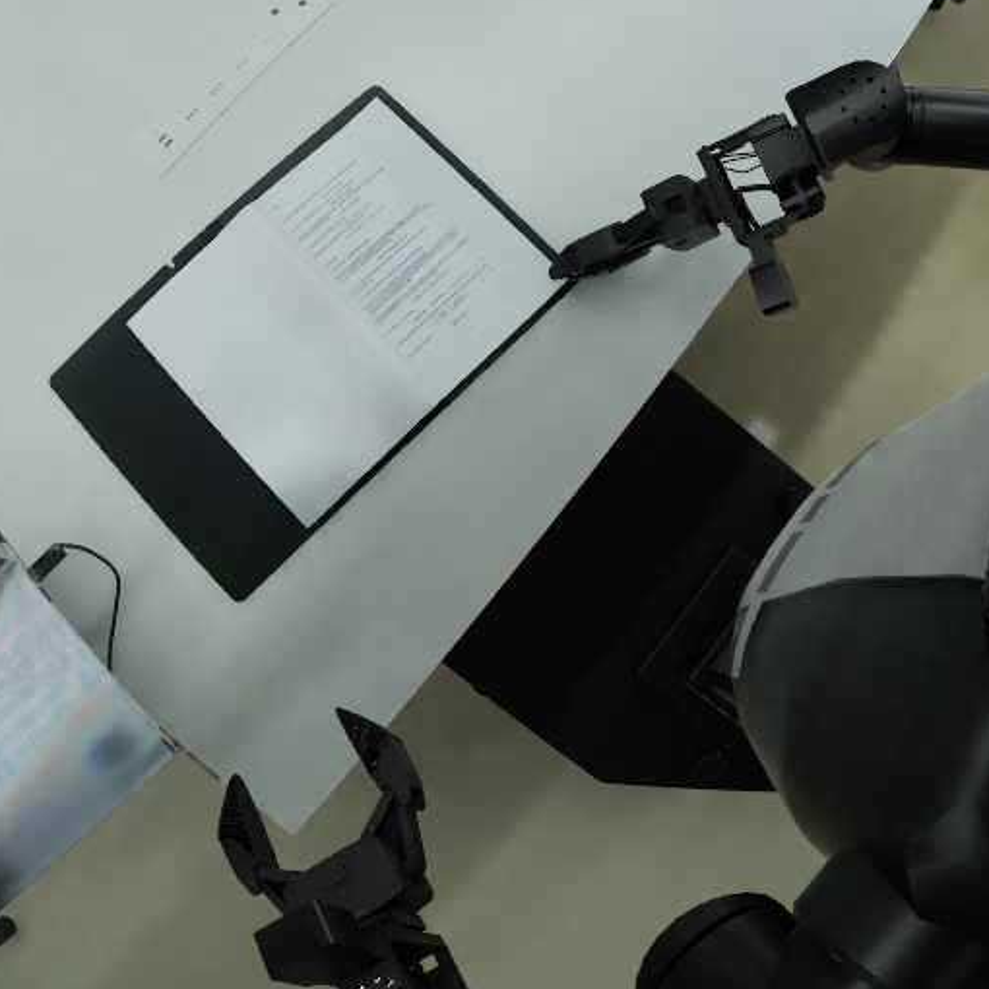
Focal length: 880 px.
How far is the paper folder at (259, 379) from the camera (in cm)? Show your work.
Actual size ≈ 49.0 cm
Edge pixels: (139, 494), (475, 174)
Apparent size = √((475 - 139)² + (494 - 174)²) = 464 px
Depth = focal length · actual size / apparent size = 880 · 49.0 / 464 = 92.9 cm
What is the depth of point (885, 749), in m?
0.29
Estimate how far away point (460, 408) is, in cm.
89.2
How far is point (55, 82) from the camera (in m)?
0.93
